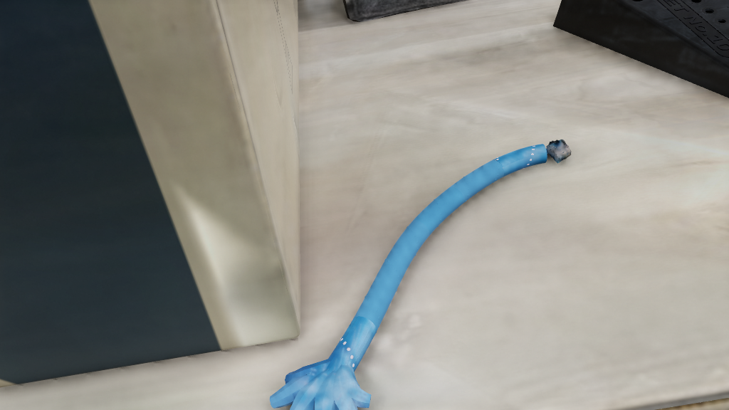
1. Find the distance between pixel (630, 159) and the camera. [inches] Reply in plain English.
Its depth is about 14.0 in.
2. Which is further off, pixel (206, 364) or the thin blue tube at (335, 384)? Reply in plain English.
Pixel (206, 364) is further.
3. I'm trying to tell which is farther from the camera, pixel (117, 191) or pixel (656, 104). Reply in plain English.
Pixel (656, 104), by depth.
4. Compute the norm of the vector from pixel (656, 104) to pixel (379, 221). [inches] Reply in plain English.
The distance is about 8.6 in.
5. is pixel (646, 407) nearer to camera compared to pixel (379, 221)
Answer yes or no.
Yes
